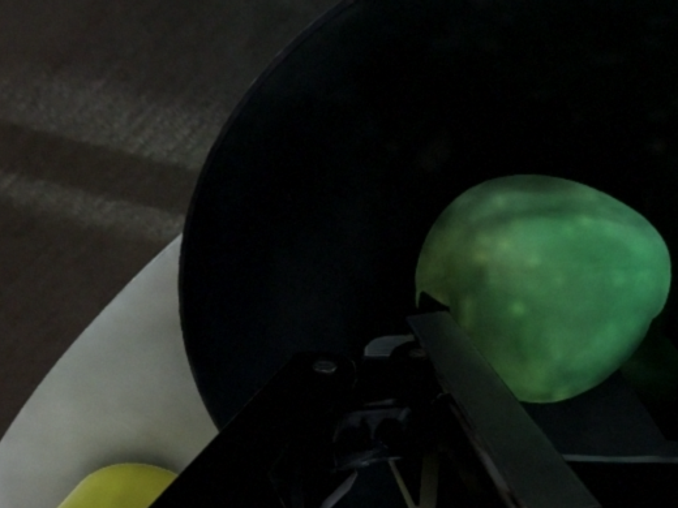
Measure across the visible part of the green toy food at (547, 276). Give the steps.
True size ≈ 5.8 cm
Opposite edges: (459, 195), (632, 355)
Apparent size = √((632 − 459)² + (355 − 195)²) = 236 px
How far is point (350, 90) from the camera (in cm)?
15.9
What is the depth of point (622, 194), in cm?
19.3
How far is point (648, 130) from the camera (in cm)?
18.1
